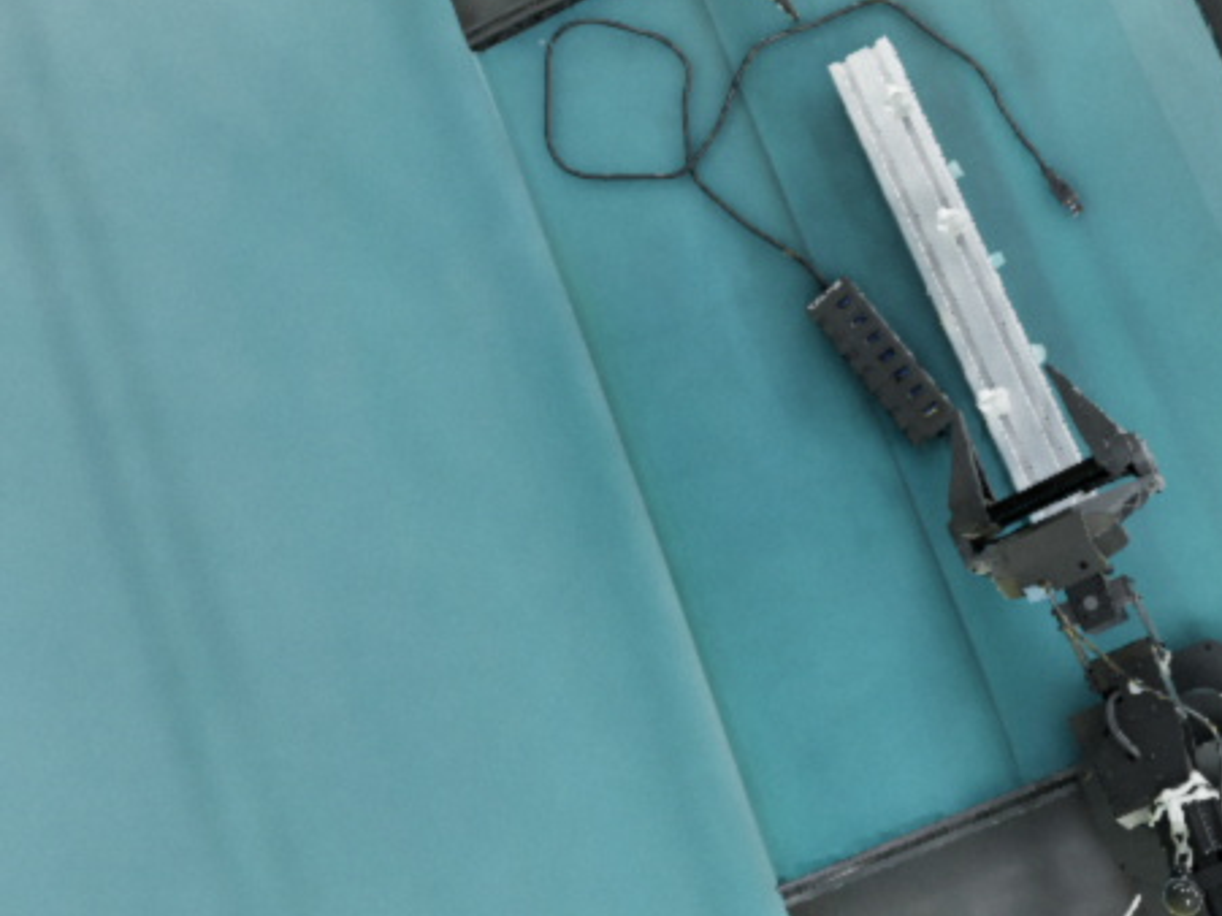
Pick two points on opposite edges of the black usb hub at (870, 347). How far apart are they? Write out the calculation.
Real size: about 17.4 cm
Edge pixels: (822, 287), (942, 437)
Size in the image = sqrt((942 - 822)^2 + (437 - 287)^2) = 192 px
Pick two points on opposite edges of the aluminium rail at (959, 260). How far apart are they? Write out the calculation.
Real size: about 6.2 cm
Edge pixels: (921, 278), (986, 248)
Size in the image = sqrt((986 - 921)^2 + (278 - 248)^2) = 72 px
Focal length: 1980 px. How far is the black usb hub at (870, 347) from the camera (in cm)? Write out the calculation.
Distance = focal length * real size / size in the image = 1980 * 17.4 / 192 = 179.4 cm
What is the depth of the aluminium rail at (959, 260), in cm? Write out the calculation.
Distance = focal length * real size / size in the image = 1980 * 6.2 / 72 = 170.5 cm
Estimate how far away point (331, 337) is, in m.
1.37
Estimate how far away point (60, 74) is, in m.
1.16
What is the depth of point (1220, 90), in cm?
173.0
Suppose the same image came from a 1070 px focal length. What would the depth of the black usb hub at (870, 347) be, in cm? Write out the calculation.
Distance = focal length * real size / size in the image = 1070 * 17.4 / 192 = 97.0 cm
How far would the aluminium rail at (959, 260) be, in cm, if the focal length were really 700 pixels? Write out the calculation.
Distance = focal length * real size / size in the image = 700 * 6.2 / 72 = 60.3 cm
